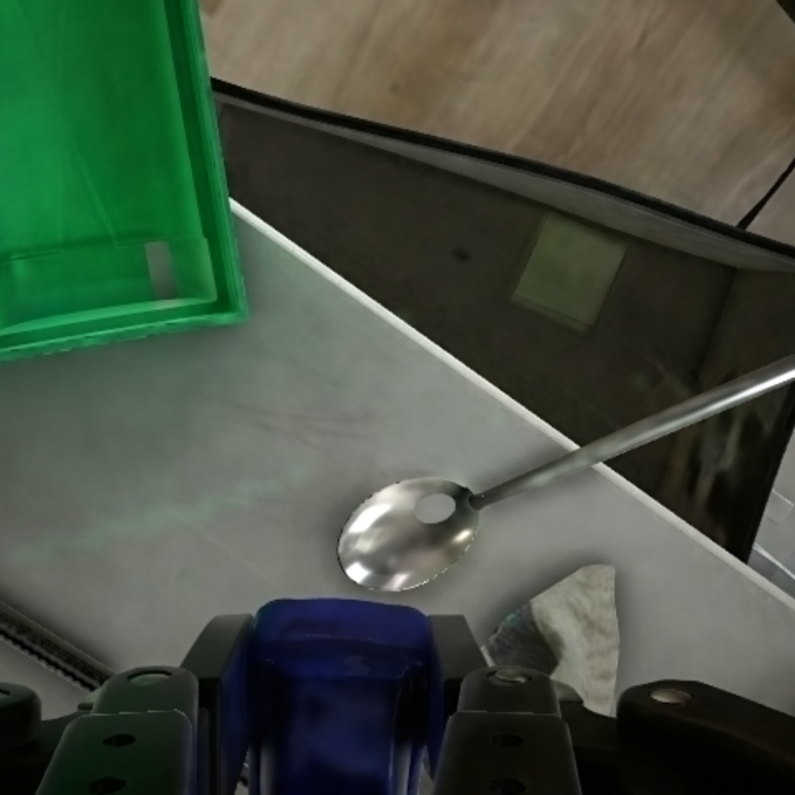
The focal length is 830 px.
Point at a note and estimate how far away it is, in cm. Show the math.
Pixel: (575, 274)
Edge pixels: (554, 309), (589, 227)
Size in pixels = sqrt((589 - 554)^2 + (309 - 227)^2) = 89 px
Real size ≈ 4.8 cm
Depth = focal length * real size / size in pixels = 830 * 4.8 / 89 = 44.8 cm
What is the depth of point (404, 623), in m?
0.140
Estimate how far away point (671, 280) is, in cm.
46.4
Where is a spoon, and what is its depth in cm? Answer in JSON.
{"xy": [381, 557], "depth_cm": 27.7}
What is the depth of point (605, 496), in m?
0.278
